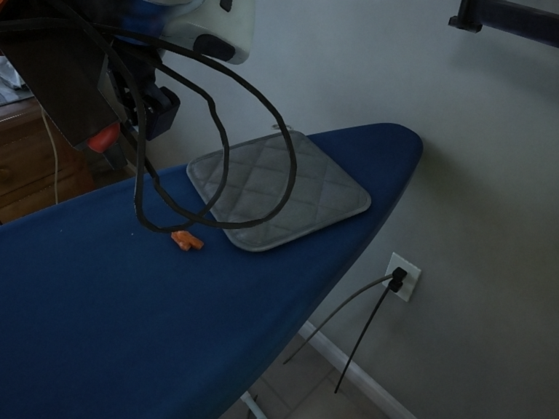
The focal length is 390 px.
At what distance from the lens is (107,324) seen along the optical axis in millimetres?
399

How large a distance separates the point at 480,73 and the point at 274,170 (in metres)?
0.336

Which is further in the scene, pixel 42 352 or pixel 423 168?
pixel 423 168

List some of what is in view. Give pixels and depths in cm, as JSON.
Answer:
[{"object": "small orange toy", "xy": [188, 240], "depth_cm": 47.0}]

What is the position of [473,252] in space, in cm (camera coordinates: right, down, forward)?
(35.9, 7.9, 72.1)

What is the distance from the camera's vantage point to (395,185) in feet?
1.933

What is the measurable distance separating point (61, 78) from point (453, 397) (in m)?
1.051

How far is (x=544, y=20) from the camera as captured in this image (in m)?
0.400

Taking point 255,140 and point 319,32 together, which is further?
point 319,32

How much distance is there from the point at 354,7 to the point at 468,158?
32.3 centimetres

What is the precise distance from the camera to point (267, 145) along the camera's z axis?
620mm

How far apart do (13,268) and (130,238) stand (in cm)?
12.8

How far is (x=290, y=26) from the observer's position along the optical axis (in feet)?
2.617

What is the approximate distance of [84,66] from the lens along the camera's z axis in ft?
0.806

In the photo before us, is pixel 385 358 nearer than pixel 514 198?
No

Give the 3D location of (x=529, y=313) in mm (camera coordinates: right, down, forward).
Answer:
(444, 184, 693)

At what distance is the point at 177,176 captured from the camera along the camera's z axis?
572 mm

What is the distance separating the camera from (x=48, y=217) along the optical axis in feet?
1.641
